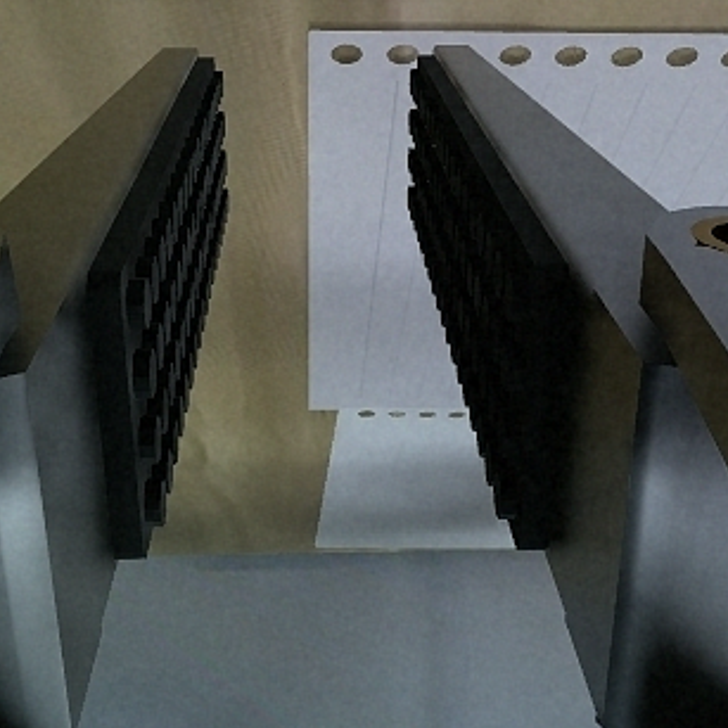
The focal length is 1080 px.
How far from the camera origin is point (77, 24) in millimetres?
174

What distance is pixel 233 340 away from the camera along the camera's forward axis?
29.2cm

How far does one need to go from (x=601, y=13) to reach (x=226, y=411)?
0.200m

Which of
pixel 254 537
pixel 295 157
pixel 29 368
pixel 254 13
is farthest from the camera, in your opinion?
pixel 254 537

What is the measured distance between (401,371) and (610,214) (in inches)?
9.39

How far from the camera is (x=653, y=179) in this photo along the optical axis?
0.217 metres

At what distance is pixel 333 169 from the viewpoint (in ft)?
0.694

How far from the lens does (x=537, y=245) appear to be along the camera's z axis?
2.65 inches

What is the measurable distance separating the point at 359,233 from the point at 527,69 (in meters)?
0.063

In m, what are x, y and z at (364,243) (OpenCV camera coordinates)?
(0.000, -0.027, 0.239)

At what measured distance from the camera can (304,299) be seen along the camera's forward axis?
270 millimetres

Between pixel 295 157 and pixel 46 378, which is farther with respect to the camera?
pixel 295 157

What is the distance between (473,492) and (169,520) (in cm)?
13.1

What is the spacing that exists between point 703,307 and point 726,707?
25 millimetres

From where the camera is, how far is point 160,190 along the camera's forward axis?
0.080 m

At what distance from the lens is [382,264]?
0.815 ft

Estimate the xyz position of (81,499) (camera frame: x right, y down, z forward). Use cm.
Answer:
(-1.6, 0.8, 6.1)

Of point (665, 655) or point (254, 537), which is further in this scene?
point (254, 537)

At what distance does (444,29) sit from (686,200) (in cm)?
7.5

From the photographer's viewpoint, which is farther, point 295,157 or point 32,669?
point 295,157

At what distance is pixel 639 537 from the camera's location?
5.4cm

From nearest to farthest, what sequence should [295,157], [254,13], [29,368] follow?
[29,368]
[254,13]
[295,157]

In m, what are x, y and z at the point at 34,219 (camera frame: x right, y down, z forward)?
(-0.021, -0.009, 0.069)
